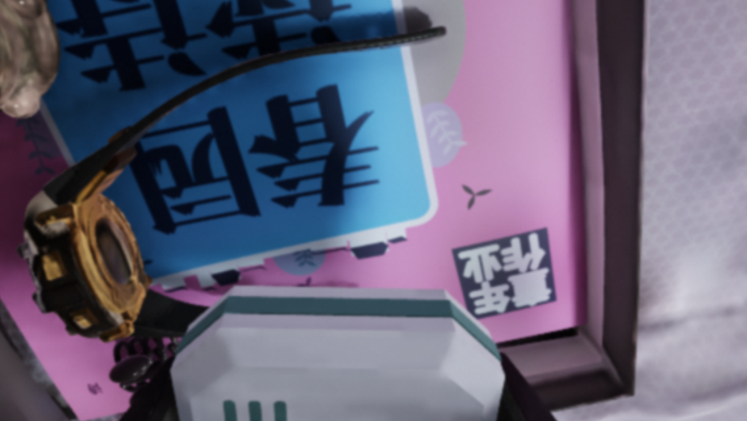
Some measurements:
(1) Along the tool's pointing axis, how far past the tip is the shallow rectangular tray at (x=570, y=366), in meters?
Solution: Ignoring sideways offset, the shallow rectangular tray at (x=570, y=366) is ahead of the fingertips along the gripper's pointing direction by 0.049 meters.
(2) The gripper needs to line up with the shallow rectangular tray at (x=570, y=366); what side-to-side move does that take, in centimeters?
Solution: The TCP must translate sideways to align with the shallow rectangular tray at (x=570, y=366), by 8.8 centimeters to the right.
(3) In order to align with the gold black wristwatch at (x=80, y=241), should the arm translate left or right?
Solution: Aligning the TCP with the gold black wristwatch at (x=80, y=241) requires a shift to the left.
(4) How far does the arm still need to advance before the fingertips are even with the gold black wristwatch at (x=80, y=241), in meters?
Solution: For the fingertips to be even with the gold black wristwatch at (x=80, y=241), the arm must advance 0.042 meters.
